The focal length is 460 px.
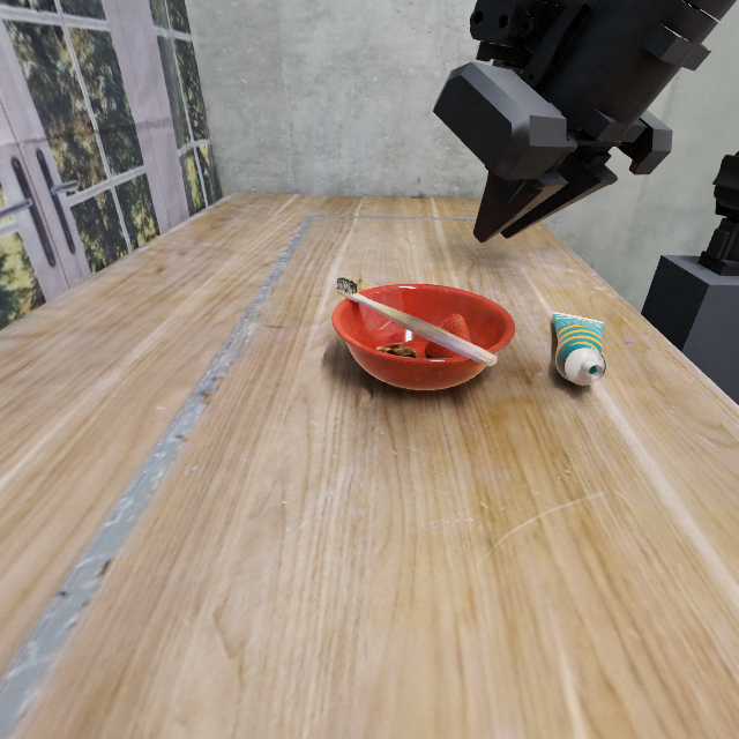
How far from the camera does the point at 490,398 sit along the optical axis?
40.3 centimetres

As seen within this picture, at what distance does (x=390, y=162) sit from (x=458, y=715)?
114.3 cm

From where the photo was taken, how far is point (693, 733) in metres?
0.19

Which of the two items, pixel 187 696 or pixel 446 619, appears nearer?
pixel 187 696

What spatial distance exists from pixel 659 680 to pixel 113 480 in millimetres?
332

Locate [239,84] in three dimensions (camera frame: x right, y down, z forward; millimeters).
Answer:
(-305, -668, 1075)

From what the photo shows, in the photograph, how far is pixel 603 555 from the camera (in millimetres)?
267

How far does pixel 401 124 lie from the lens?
108.7 cm

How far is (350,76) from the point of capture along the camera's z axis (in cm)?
104.8

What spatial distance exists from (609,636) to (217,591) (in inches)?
7.93

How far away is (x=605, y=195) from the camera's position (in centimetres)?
112.8

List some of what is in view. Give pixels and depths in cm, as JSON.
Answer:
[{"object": "wooden toothbrush", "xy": [408, 323], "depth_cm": 38.9}]

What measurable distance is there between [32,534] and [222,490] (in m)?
0.11

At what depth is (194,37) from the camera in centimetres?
103.6

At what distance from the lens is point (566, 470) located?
32.7 cm

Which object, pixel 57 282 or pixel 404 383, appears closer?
pixel 404 383

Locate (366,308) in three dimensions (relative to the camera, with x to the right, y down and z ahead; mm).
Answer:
(-3, -62, 465)

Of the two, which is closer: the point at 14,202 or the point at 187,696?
the point at 187,696
